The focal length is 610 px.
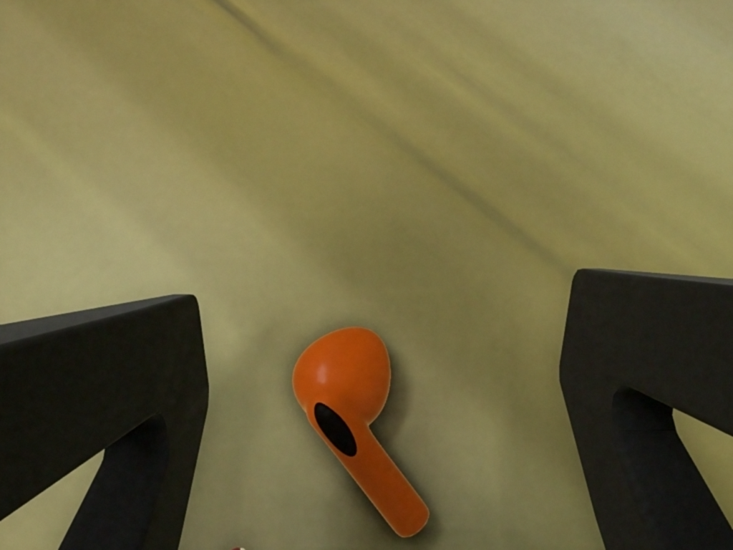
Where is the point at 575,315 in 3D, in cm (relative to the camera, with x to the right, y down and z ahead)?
(2.3, 0.4, 6.6)

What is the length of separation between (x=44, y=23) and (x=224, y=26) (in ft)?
0.129

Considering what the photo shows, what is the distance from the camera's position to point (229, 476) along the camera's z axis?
0.101m

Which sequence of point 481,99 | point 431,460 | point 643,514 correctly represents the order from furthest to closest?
1. point 481,99
2. point 431,460
3. point 643,514

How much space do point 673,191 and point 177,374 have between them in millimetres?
101

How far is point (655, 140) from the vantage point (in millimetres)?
123

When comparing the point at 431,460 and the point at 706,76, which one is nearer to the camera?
the point at 431,460

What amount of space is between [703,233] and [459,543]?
73 mm

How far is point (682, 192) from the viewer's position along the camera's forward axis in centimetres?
11.9

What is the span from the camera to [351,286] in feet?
0.370

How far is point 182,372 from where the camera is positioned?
6.3cm

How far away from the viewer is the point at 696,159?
122 millimetres

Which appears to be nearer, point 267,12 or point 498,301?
point 498,301

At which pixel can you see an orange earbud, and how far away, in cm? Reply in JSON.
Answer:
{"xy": [343, 407], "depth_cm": 9.2}

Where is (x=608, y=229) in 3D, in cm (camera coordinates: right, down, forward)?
(4.6, -0.9, 11.7)

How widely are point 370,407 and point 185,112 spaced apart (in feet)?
0.237

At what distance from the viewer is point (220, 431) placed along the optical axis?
0.341 ft

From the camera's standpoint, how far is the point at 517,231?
0.382ft
